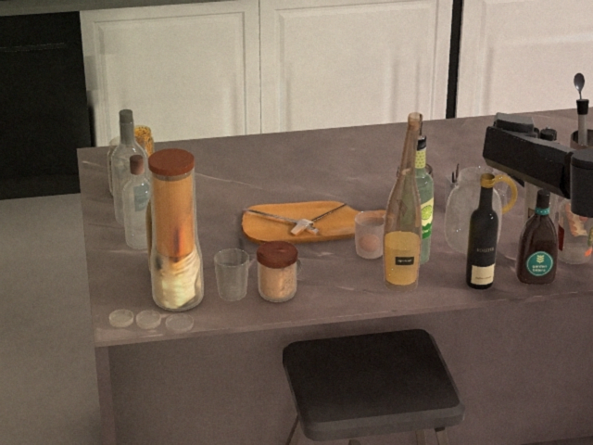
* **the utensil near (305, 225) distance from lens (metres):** 3.20
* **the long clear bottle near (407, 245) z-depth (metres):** 2.94
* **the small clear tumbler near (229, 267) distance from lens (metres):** 2.93
